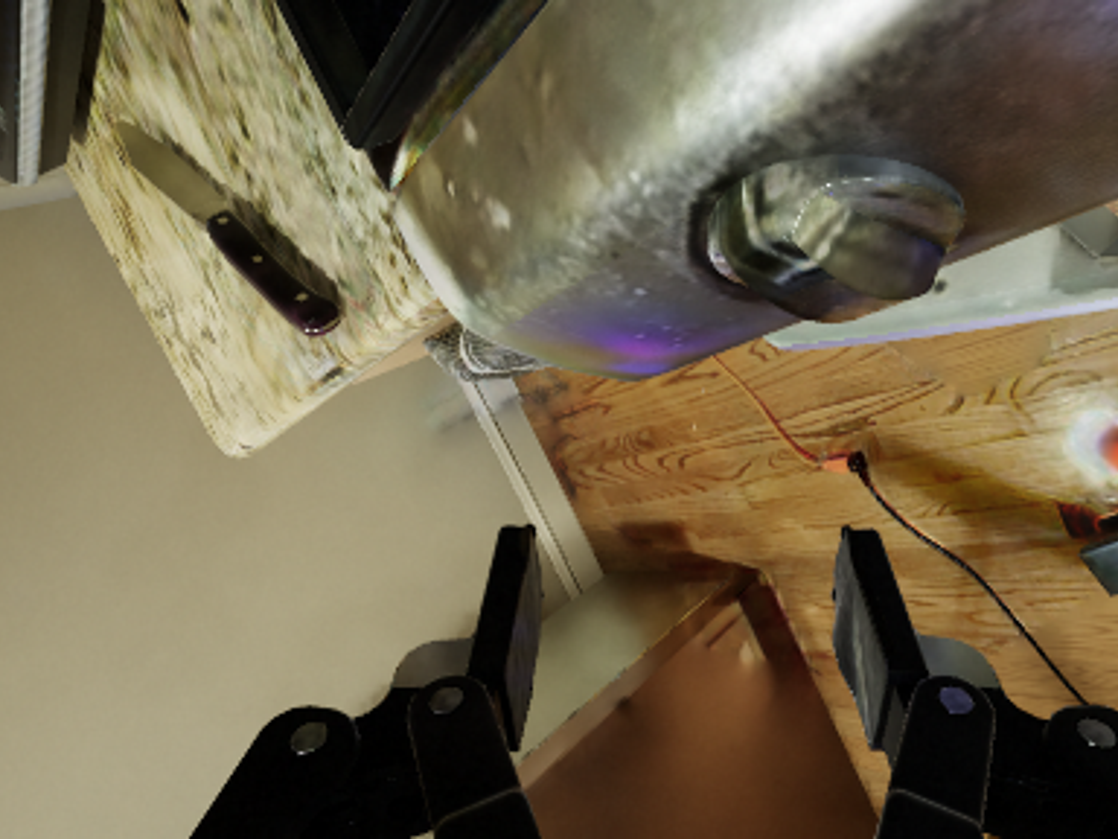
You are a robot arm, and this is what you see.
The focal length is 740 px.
When the burner knob and the paring knife are compared by camera distance, the farther is the paring knife.
The distance between the camera and the stove at [379, 106] comes out to 7.1 in.
The width across the burner knob works out to 2.0 in.
